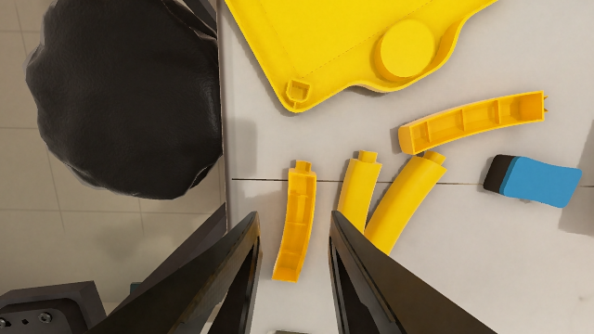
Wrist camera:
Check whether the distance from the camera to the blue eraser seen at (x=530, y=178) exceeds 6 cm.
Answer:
yes
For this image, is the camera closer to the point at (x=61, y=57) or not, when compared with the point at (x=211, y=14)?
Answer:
yes
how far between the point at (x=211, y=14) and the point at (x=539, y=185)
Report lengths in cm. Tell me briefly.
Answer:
My estimate is 80.6 cm.
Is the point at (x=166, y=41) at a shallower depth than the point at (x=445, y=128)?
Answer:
no
